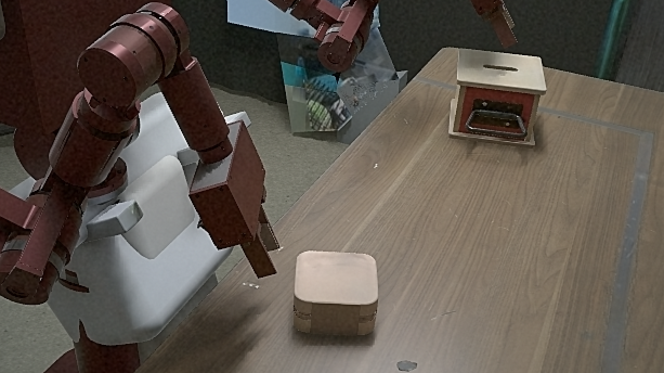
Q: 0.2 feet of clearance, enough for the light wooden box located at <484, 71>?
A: no
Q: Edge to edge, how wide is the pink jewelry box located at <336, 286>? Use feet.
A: About 0.3 feet, judging by the image.
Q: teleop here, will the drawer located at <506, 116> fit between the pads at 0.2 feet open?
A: no
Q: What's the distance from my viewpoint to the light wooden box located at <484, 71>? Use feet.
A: Estimated at 4.2 feet.
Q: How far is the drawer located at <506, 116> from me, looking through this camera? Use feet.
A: Its depth is about 4.1 feet.
